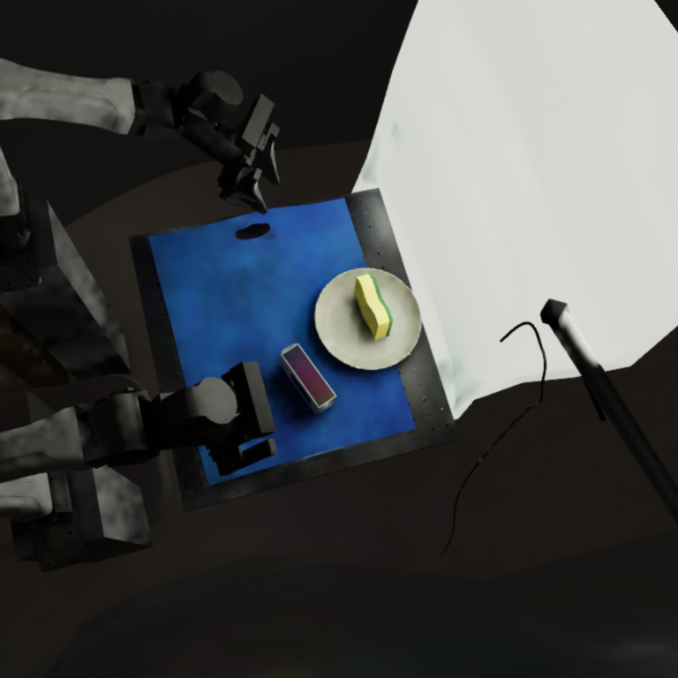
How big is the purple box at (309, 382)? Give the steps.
Actual size ≈ 12.7 cm
Edges: (285, 347), (327, 407)
Apparent size = sqrt((327 - 285)^2 + (407 - 347)^2) = 73 px
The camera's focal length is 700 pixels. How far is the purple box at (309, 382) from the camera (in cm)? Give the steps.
Distance = focal length * actual size / apparent size = 700 * 12.7 / 73 = 121.8 cm
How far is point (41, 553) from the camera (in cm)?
113.6
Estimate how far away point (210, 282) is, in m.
1.308
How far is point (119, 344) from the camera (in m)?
1.886
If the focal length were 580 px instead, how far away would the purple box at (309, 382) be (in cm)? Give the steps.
Distance = focal length * actual size / apparent size = 580 * 12.7 / 73 = 100.9 cm
